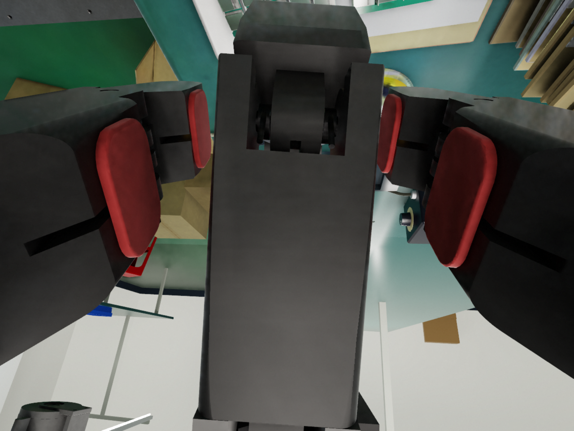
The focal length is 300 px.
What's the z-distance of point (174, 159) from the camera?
0.131 metres
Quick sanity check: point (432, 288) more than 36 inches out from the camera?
yes
